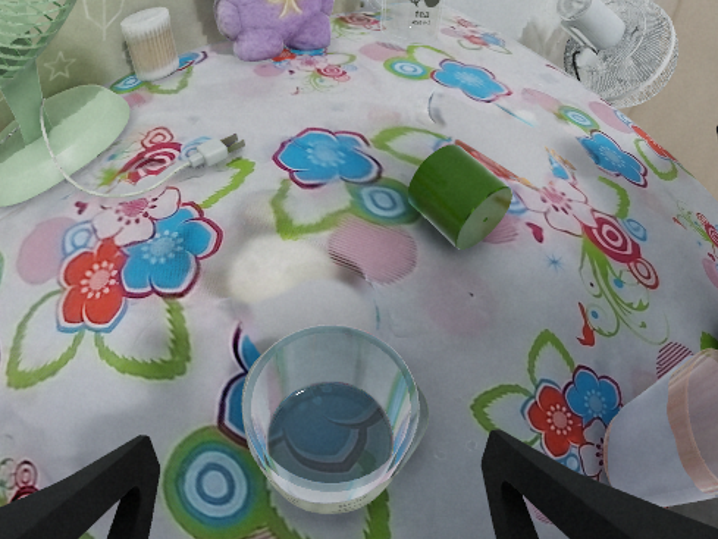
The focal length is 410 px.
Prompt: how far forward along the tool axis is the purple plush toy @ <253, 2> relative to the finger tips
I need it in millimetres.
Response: Looks like 368 millimetres.

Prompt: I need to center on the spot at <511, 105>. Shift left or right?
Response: Right, that's it.

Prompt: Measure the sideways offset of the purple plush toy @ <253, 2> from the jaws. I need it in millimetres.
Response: 70 millimetres to the left or so.

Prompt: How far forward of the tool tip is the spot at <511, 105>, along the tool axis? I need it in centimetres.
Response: Something like 33.3 centimetres.

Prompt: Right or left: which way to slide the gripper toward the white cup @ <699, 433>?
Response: Right, as far as I can tell.

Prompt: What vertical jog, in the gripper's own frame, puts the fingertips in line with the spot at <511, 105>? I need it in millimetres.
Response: It's 127 millimetres up in the gripper's frame.

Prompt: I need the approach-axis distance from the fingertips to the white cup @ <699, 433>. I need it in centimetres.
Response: Roughly 2.9 centimetres.

